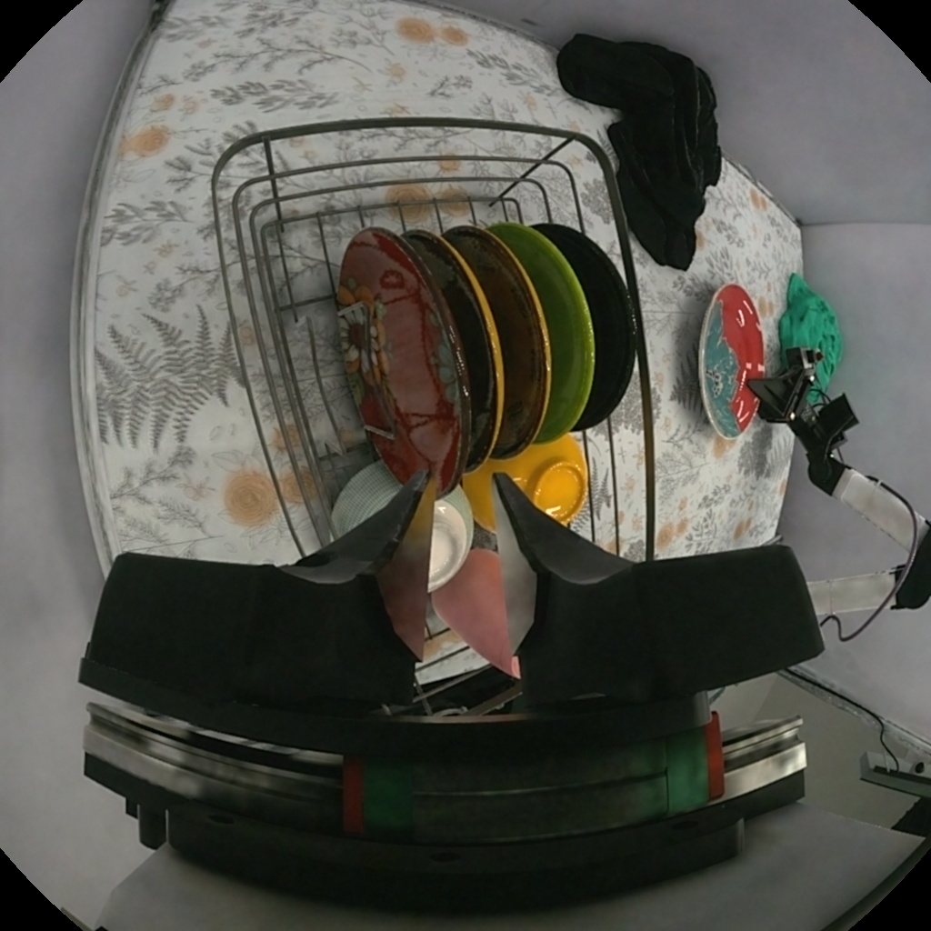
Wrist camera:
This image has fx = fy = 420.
How far in the gripper's pointing direction does the dish rack located at (x=275, y=134) lie beyond the fingertips? I need it in centimeters. Tell me briefly. Around 13 cm to go.
Is 40 cm more than the distance from the fingertips to pixel (x=650, y=453)? (Y/N) Y
The dish rack located at (x=275, y=134) is on the left or the right of the end effector? Tell me briefly. Left.
Along the direction of approach, how far does pixel (x=173, y=492) lie ahead of the tips? I need it in centimeters. Tell me briefly. 5 cm.
How far forward, along the gripper's axis, is pixel (x=135, y=330) from the tips of the jaws? I need it in centimeters. Tell me briefly. Pixel (x=135, y=330) is 13 cm ahead.
